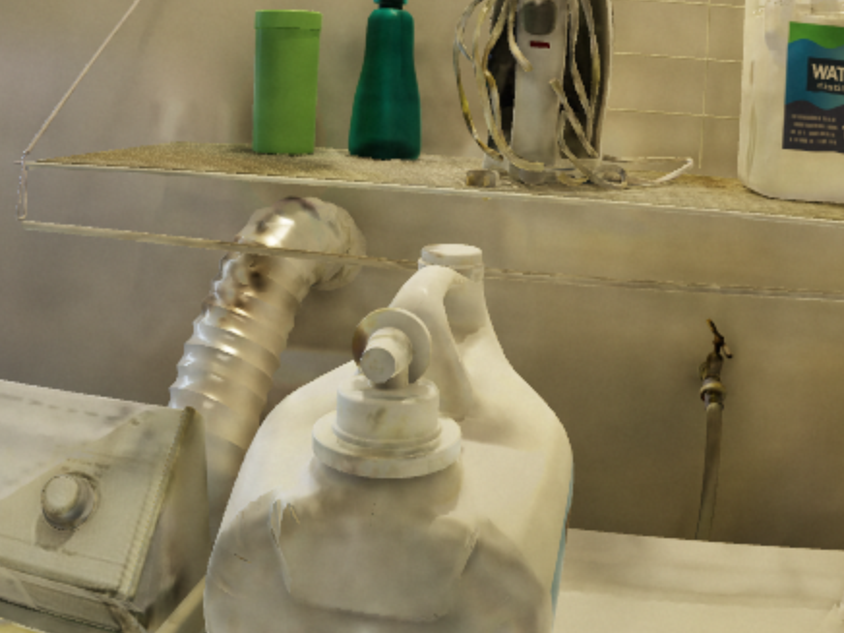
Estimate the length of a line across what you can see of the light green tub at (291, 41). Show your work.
True span ≈ 14.0 cm
Opposite edges: (286, 154), (288, 9)
Apparent span = √((288 − 286)² + (154 − 9)²) = 145 px
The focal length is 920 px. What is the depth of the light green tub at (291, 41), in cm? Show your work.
Depth = focal length × true span ÷ apparent span = 920 × 14.0 ÷ 145 = 88.8 cm
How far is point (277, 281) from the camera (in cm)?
86.2
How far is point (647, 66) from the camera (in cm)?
91.1
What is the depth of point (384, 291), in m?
1.008
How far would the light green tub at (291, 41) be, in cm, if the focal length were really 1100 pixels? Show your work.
Depth = focal length × true span ÷ apparent span = 1100 × 14.0 ÷ 145 = 106.2 cm
